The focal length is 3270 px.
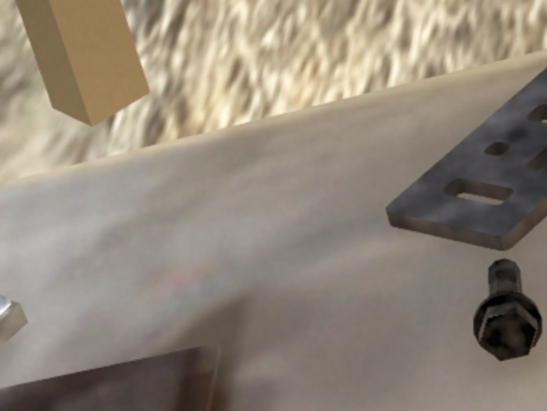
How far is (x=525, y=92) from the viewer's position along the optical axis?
1.853ft

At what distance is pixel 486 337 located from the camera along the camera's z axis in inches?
19.55

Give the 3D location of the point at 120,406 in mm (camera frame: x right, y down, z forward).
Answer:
(-24, 32, 515)

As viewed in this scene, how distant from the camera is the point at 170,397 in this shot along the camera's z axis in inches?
20.22

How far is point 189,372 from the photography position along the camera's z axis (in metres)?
0.518

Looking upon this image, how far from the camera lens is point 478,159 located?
0.550 m

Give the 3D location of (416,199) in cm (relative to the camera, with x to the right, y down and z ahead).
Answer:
(2.4, -0.1, 54.4)

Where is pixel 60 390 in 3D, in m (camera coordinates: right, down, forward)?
(-0.034, 0.030, 0.524)

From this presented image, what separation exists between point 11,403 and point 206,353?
3.3 cm

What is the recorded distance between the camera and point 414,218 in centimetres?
53.9

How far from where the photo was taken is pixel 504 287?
19.96 inches

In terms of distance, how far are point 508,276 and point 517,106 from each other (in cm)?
5.8

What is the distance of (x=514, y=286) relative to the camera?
508 millimetres

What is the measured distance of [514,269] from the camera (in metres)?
0.514

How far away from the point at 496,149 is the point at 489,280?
46mm

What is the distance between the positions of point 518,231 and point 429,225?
16 mm
